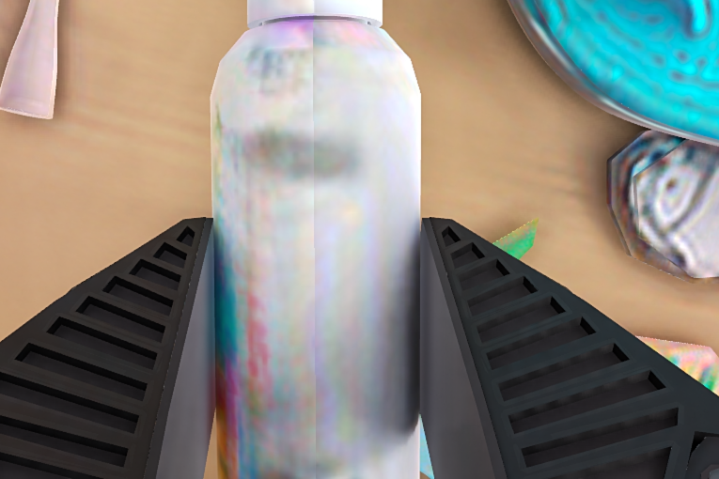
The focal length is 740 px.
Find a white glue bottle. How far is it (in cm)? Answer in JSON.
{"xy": [304, 322], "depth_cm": 9.7}
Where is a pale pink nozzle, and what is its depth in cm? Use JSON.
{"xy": [26, 67], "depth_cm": 17.3}
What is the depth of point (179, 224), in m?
0.106
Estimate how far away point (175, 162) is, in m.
0.187
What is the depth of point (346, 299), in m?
0.097
